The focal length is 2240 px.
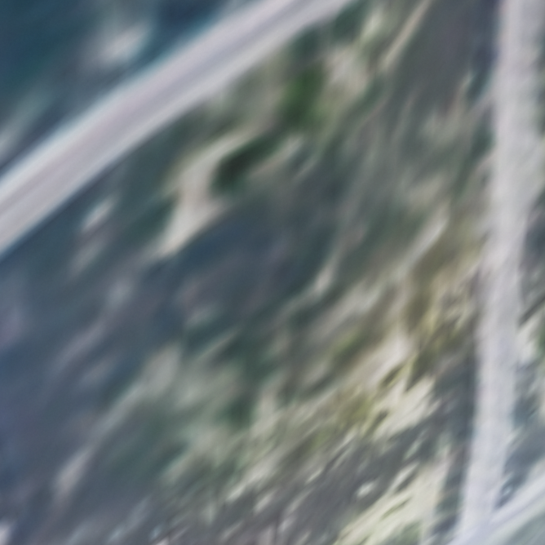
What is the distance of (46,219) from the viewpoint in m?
0.298

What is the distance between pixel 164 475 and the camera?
371 mm

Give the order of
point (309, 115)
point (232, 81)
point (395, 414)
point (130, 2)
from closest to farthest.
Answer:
point (130, 2)
point (232, 81)
point (309, 115)
point (395, 414)

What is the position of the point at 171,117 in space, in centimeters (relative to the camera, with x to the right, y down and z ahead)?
(-1.4, -2.1, 30.9)

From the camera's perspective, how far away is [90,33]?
11.00 inches

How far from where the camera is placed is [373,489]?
44.2 centimetres

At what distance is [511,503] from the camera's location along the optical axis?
0.497m

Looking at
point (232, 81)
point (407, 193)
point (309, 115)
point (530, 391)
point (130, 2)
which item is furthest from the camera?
point (530, 391)

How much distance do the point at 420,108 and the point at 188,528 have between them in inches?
3.33

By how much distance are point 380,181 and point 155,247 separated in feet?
0.174

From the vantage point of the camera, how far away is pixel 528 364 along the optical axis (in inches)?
17.98

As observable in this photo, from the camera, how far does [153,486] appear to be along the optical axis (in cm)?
37.0

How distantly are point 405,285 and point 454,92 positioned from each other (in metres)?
0.039

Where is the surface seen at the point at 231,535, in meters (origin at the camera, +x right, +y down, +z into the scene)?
(-0.007, 0.048, 0.406)

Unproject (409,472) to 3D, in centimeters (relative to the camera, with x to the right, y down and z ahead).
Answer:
(2.7, 4.0, 44.9)

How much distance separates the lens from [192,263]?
33.8cm

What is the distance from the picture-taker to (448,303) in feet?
1.366

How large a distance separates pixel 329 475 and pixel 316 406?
0.028 m

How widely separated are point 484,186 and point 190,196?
9.2cm

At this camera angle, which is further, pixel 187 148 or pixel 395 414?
pixel 395 414

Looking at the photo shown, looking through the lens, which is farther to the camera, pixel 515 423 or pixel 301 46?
pixel 515 423

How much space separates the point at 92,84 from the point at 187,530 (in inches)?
4.90

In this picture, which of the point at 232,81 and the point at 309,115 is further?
the point at 309,115
